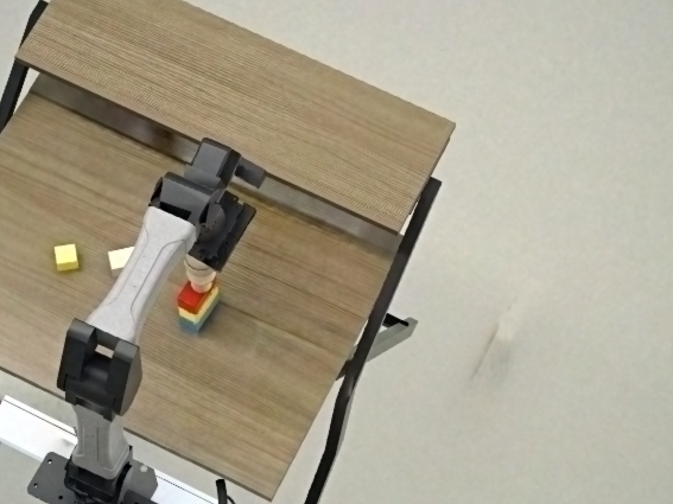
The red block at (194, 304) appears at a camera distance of 2.9 m.
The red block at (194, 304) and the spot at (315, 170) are 0.3 m apart.
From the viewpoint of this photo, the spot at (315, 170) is 2.9 m away.
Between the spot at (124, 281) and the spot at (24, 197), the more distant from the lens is the spot at (24, 197).
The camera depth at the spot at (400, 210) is 2.9 m.
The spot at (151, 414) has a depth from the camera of 2.9 m.
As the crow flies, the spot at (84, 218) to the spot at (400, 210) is 0.5 m.
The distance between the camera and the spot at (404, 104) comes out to 3.0 m.
